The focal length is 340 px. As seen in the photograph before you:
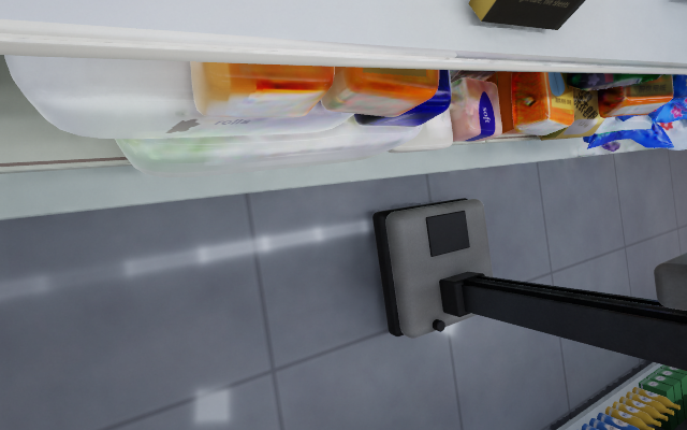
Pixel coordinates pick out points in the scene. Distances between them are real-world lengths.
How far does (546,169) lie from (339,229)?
53.12 inches

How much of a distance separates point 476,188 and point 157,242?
4.561 ft

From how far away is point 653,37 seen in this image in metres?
0.370

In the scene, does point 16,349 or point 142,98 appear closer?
point 142,98

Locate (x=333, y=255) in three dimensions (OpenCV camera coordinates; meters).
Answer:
(-0.039, 0.155, 1.322)

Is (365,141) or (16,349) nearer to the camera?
(365,141)

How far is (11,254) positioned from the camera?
2.964 feet

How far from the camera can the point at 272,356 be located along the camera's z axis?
1.199 meters

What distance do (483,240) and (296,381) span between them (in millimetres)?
909

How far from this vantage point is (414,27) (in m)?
0.221

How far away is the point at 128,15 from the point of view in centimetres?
14.9

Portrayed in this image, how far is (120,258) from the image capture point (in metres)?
1.012

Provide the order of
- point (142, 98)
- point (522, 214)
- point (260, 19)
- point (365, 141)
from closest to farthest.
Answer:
point (260, 19) < point (142, 98) < point (365, 141) < point (522, 214)

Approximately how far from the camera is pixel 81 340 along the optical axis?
96.1cm

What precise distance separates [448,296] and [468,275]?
11.4 cm

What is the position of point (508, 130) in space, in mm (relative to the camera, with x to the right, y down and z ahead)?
(443, -227, 925)

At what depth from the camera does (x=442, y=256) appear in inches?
51.56
